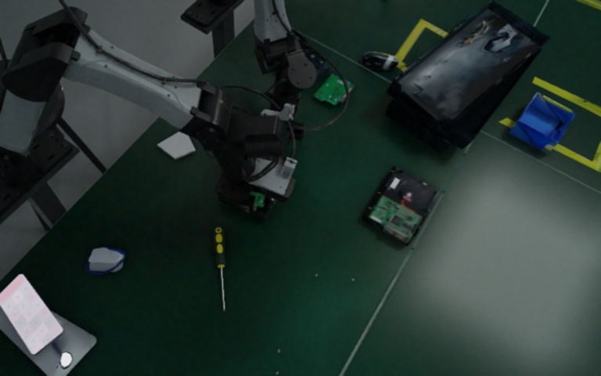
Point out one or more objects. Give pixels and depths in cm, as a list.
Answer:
- phone (30, 317): 88.2 cm
- white slab (170, 145): 111.7 cm
- black tray (437, 92): 114.9 cm
- hard drive (395, 218): 105.6 cm
- blue square container (546, 119): 123.0 cm

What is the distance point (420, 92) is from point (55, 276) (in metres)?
0.810

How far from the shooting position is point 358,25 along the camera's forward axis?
1332mm

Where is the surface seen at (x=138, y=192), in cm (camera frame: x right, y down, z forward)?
(-32.4, 0.9, 106.7)

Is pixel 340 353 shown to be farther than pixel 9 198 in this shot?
No

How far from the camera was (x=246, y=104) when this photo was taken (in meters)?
1.190

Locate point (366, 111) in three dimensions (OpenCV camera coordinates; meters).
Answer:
(0.149, -0.172, 1.206)

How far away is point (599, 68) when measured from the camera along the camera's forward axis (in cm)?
132.4

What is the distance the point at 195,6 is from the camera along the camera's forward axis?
1.284 meters

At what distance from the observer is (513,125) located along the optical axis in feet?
3.943

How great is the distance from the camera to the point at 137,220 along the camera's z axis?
1038mm

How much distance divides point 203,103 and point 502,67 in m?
0.730

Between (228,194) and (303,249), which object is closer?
(228,194)

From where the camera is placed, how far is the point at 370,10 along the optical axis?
136.0 centimetres

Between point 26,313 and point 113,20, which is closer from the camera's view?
point 26,313

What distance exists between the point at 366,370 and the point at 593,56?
3.234 ft

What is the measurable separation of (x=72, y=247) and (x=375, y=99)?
0.713 meters

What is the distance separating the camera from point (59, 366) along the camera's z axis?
2.909 ft
